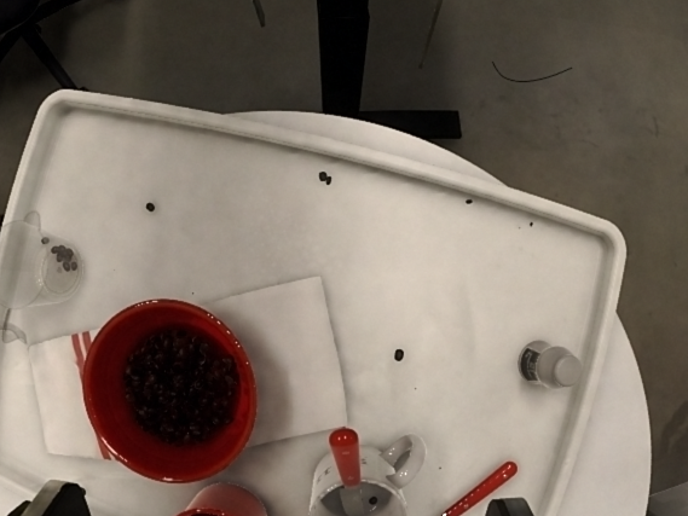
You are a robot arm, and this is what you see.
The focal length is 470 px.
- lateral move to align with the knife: right: 1.8 centimeters
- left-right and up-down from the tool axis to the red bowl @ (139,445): left: 17.4 centimeters, down: 18.5 centimeters
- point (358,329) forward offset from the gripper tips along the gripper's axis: 32.6 centimeters
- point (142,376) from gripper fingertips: 37.4 centimeters
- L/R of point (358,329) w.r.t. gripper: right
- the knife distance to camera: 27.2 centimeters
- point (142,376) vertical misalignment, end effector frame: down: 13.5 centimeters
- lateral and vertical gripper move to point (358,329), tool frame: right: 3.2 centimeters, down: 9.2 centimeters
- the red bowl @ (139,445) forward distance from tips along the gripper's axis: 25.6 centimeters
